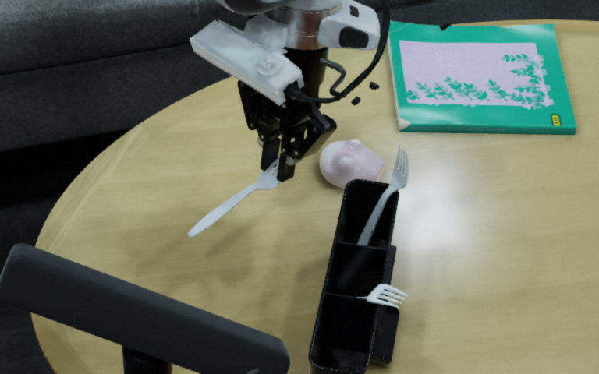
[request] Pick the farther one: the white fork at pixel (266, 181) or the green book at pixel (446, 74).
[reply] green book
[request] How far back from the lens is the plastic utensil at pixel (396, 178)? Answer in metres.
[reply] 1.51
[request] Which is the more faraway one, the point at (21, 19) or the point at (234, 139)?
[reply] point at (21, 19)
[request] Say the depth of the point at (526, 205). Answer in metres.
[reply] 1.67
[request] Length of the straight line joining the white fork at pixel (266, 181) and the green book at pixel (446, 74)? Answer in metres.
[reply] 0.37
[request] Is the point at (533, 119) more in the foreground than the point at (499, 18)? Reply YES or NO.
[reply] YES
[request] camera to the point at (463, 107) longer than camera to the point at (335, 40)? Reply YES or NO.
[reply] YES
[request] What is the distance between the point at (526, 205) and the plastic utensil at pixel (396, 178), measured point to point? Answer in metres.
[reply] 0.23
